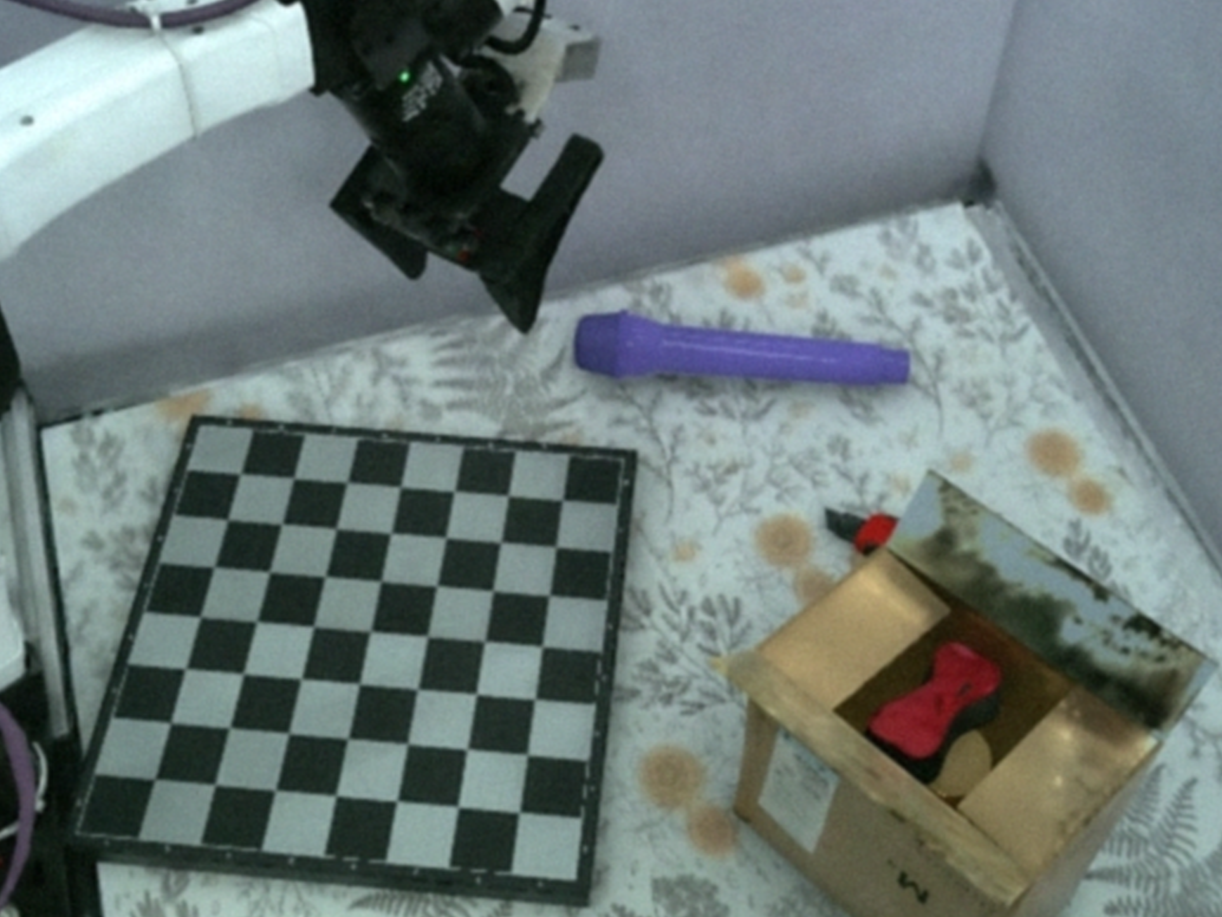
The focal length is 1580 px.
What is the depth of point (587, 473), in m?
1.06
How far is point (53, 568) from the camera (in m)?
1.06
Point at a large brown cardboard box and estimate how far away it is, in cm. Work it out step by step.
Position in the image: (1105, 714)
Edges: (782, 625), (1103, 844)
Apparent span = √((1103 - 782)² + (844 - 625)²) = 389 px
Real span ≈ 19.0 cm
Distance from the camera = focal length × real span / apparent span = 1580 × 19.0 / 389 = 77.2 cm
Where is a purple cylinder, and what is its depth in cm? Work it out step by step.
Position in the image: (674, 348)
Edges: (572, 343), (909, 353)
Apparent span = √((909 - 572)² + (353 - 343)²) = 337 px
Real span ≈ 23.6 cm
Distance from the camera = focal length × real span / apparent span = 1580 × 23.6 / 337 = 110.6 cm
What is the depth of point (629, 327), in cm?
109.4
